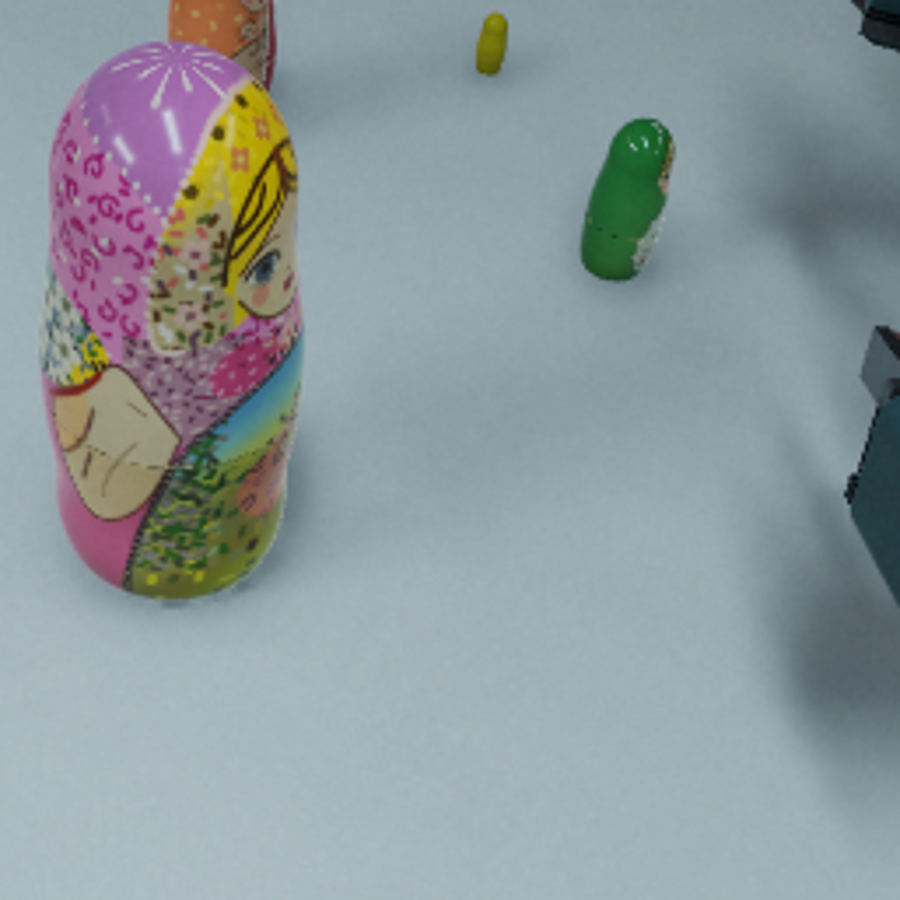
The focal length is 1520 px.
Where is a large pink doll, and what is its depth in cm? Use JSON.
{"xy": [155, 323], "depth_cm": 40.3}
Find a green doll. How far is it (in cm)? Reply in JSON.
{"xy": [632, 176], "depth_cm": 59.2}
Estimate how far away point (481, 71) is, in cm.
71.6
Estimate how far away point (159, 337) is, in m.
0.406
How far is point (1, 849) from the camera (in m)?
0.432
